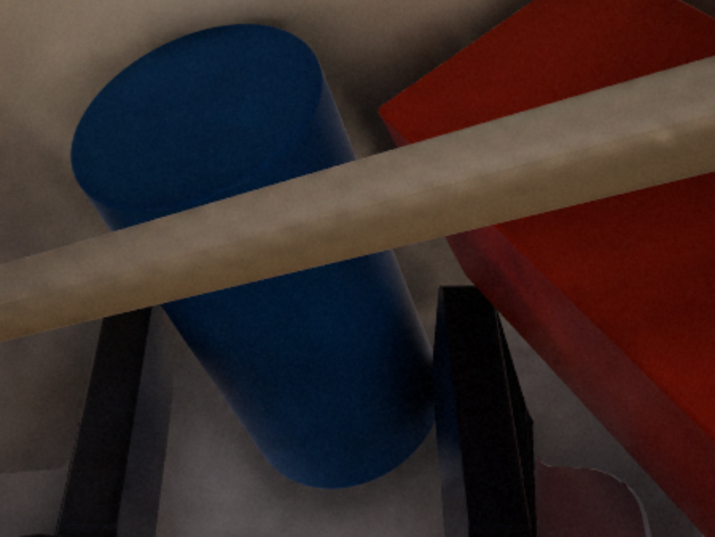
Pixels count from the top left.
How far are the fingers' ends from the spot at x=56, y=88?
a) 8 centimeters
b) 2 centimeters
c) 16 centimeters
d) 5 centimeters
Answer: d
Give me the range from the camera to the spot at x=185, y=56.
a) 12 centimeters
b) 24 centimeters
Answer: a
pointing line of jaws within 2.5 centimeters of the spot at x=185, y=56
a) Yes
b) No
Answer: b
